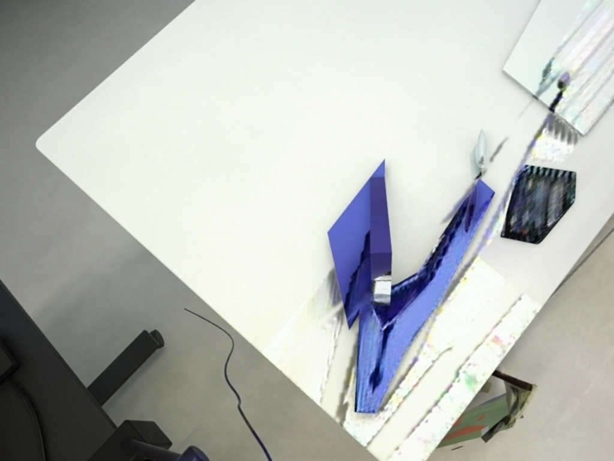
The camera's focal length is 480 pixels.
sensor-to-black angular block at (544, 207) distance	64.0 cm
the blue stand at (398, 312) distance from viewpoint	59.1 cm
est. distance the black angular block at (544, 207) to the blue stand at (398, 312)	24.6 cm
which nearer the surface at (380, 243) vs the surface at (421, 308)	the surface at (380, 243)
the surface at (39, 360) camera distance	74.8 cm
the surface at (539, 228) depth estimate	63.2 cm
